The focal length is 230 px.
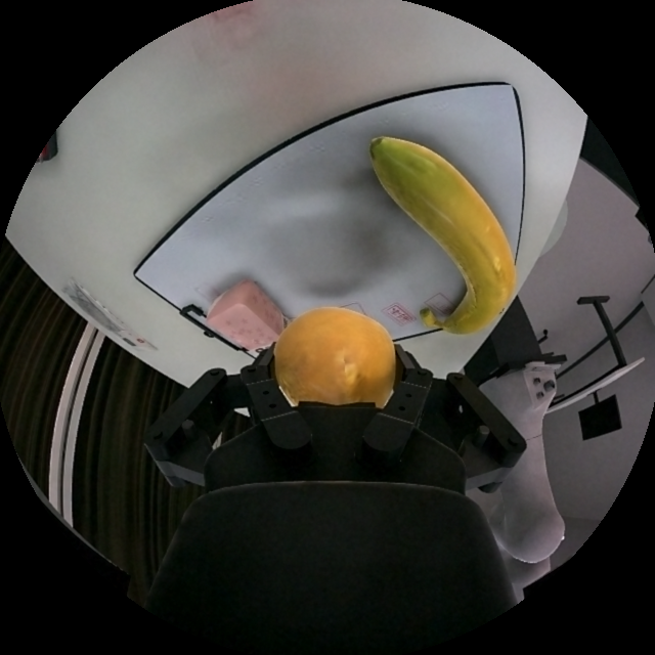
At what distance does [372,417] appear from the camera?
0.260 ft

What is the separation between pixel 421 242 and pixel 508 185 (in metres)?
0.073

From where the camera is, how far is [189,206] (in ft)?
0.387

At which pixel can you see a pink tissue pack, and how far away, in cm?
(243, 308), 15.8 cm

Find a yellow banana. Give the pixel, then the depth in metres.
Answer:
[415,183], 0.078 metres

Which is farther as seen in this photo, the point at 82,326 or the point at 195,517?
the point at 82,326

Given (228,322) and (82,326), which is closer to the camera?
(228,322)

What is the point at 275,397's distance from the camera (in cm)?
8.1

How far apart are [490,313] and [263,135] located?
0.188m

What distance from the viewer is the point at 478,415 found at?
0.073 metres

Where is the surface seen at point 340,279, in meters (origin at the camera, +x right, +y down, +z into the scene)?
(0.010, -0.036, 0.172)

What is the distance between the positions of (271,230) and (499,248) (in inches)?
5.34

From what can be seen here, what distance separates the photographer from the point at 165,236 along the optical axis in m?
0.129

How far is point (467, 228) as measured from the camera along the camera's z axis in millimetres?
88

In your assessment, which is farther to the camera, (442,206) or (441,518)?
(442,206)

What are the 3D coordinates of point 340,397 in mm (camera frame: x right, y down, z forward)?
(6, 35, 111)

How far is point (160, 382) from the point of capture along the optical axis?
0.502 meters

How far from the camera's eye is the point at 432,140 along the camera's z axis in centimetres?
8.0

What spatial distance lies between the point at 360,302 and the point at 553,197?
183 millimetres
